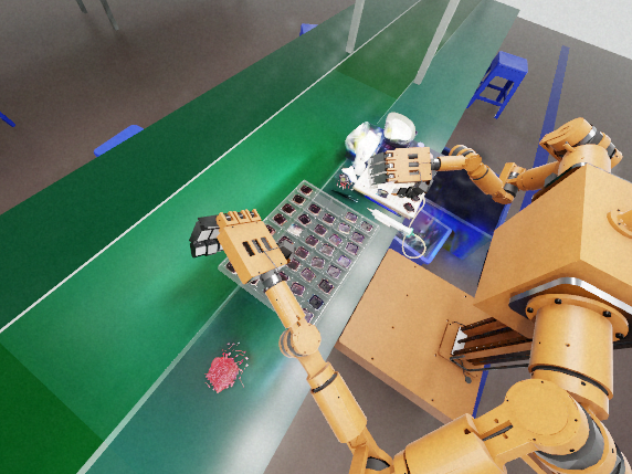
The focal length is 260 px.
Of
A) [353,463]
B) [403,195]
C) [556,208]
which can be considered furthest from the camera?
[403,195]

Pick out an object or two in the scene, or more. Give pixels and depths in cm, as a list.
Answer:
- clear plastic tray (334,203): 105.9 cm

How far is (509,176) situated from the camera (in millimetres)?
1097

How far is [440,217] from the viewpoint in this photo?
1727 mm

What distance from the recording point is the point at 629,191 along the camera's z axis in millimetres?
573

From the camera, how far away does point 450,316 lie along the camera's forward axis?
131.1cm

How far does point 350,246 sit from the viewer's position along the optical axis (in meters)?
0.967

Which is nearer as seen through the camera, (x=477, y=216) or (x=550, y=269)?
(x=550, y=269)

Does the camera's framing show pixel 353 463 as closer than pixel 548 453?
No

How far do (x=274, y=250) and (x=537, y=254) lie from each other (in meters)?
0.580

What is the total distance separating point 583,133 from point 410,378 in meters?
1.045

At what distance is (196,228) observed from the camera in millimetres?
612

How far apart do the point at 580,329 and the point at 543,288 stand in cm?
8.2

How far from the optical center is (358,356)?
3.889 ft

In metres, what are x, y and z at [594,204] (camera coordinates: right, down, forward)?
(0.564, -0.065, 0.538)

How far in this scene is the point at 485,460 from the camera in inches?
15.25

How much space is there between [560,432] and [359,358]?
0.899 m

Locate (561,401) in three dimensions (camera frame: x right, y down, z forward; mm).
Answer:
(350, 234, 380)
